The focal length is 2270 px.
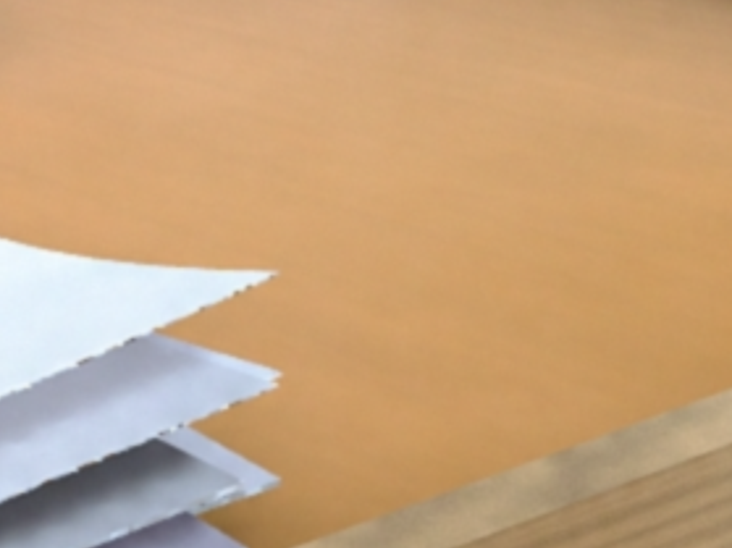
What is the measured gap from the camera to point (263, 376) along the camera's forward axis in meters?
0.22

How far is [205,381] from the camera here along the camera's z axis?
218 millimetres

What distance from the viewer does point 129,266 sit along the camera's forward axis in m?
0.24

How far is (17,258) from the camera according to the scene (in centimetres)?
26.0
